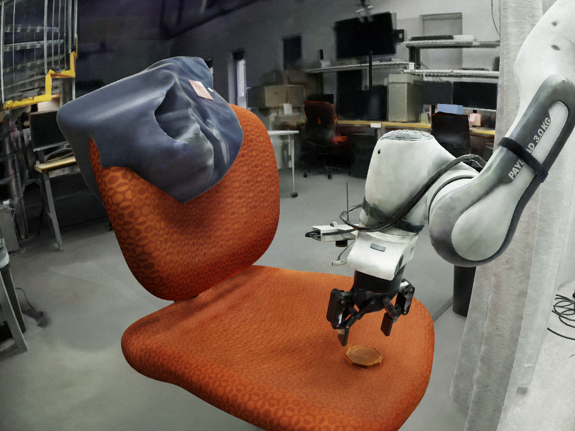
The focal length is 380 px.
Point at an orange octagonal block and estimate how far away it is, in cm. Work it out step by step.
Pixel: (363, 359)
Edges: (346, 352), (381, 360)
Span in the image = sqrt((381 - 346)**2 + (360 - 352)**2) = 36 px
Actual span ~ 6.4 cm
Distance = focal length * actual span / span in the image = 380 * 6.4 / 36 = 67.6 cm
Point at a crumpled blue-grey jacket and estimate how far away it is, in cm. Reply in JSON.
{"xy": [192, 146], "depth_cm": 54.6}
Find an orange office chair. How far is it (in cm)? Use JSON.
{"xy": [285, 335], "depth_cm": 75.2}
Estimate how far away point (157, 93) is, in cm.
52.8
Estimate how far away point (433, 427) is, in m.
1.17
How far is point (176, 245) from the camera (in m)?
0.62
